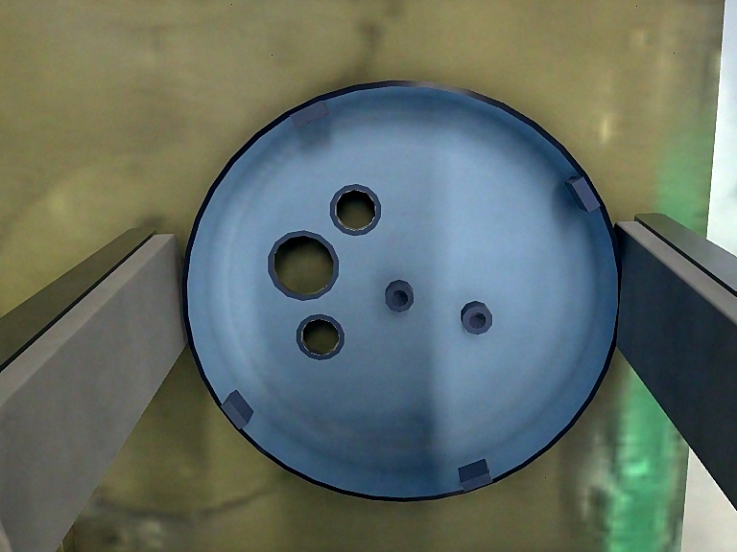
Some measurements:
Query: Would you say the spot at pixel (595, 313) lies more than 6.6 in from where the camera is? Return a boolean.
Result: false
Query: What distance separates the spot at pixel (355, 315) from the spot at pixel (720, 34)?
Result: ~2.9 in
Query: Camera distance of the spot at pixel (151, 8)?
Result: ~3.7 in
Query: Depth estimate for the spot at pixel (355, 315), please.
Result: ~3.8 in
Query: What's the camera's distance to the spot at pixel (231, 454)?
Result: ~4.5 in
